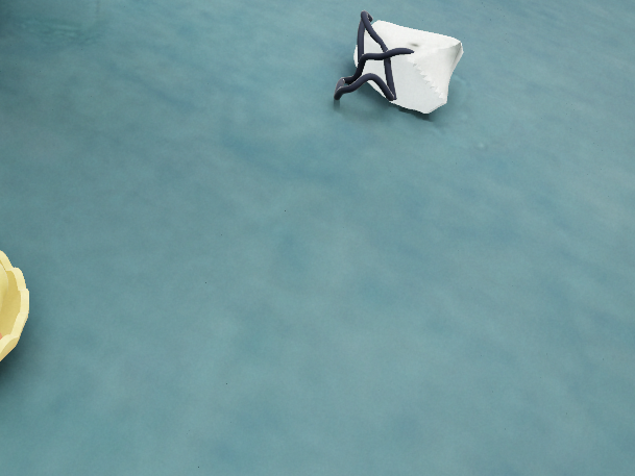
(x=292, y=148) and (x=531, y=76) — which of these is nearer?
(x=292, y=148)

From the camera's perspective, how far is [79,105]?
0.32 metres

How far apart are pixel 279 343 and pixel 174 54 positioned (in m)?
0.15

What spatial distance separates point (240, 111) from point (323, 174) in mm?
44

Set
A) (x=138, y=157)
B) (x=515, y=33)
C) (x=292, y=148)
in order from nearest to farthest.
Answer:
(x=138, y=157), (x=292, y=148), (x=515, y=33)

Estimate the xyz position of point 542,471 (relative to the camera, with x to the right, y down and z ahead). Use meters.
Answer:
(0.064, 0.066, 0.246)

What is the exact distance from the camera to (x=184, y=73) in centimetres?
34.7

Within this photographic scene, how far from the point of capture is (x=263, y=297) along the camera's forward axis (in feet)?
0.88

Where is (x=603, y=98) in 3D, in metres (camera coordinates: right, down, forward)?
(0.139, -0.068, 0.422)

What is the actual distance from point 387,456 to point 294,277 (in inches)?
2.69

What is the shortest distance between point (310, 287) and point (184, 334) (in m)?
0.05

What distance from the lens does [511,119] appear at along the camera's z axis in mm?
385

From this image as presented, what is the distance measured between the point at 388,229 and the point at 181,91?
3.90 inches

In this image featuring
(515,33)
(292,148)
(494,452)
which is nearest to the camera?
(494,452)

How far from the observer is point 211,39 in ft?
1.22

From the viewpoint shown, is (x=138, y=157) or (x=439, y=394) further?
(x=138, y=157)

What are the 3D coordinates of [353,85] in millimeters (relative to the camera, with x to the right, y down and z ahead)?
(14, -60, 342)

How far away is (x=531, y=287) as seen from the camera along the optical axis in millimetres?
304

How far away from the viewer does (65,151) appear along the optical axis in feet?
0.97

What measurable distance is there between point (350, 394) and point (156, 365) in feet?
0.18

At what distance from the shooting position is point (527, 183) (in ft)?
1.15

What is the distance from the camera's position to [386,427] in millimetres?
244

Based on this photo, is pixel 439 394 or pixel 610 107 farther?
pixel 610 107
